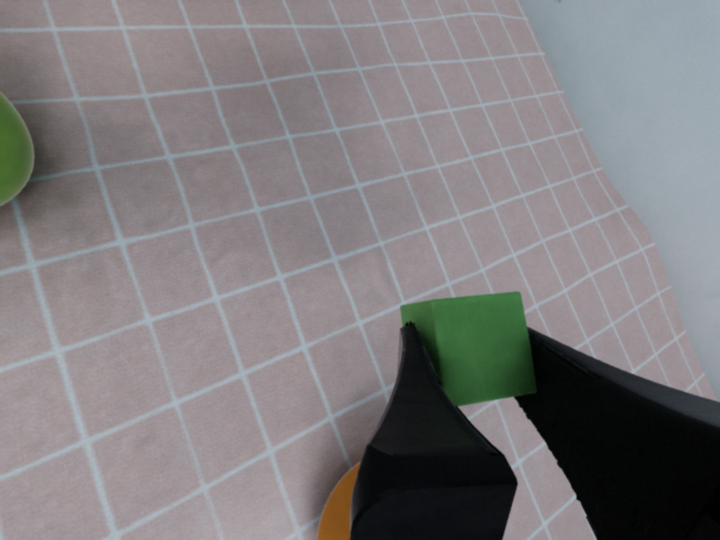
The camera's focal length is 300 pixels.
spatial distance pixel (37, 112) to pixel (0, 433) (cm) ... 17.0
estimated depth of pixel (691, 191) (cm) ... 29.0
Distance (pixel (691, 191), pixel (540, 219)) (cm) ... 15.0
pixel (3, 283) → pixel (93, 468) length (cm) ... 10.3
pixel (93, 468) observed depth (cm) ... 15.1
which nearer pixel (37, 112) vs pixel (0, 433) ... pixel (0, 433)
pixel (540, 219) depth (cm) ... 28.4
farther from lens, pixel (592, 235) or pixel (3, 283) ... pixel (592, 235)
